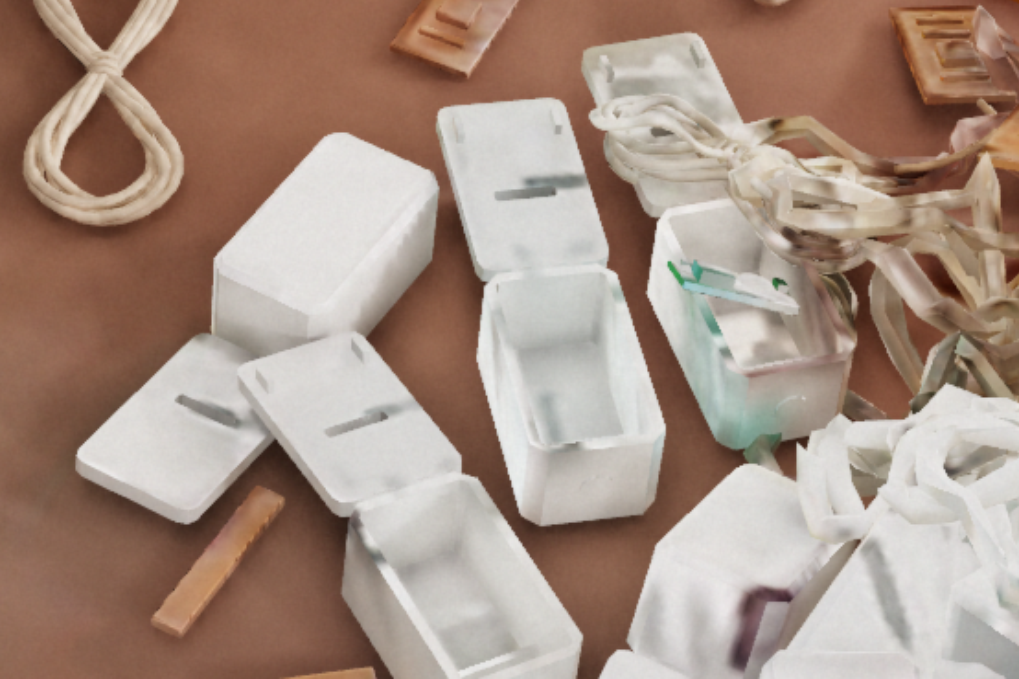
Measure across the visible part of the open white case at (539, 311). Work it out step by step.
True size ≈ 1.6 cm
Edges: (480, 328), (621, 289)
Apparent size = √((621 − 480)² + (328 − 289)²) = 146 px
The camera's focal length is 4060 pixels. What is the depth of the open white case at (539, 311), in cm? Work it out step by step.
Distance = focal length × true size ÷ apparent size = 4060 × 1.6 ÷ 146 = 44.5 cm
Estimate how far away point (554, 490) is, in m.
0.435
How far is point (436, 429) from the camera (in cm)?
43.2
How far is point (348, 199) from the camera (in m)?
0.455
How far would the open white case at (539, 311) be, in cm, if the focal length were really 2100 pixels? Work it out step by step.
Distance = focal length × true size ÷ apparent size = 2100 × 1.6 ÷ 146 = 23.0 cm
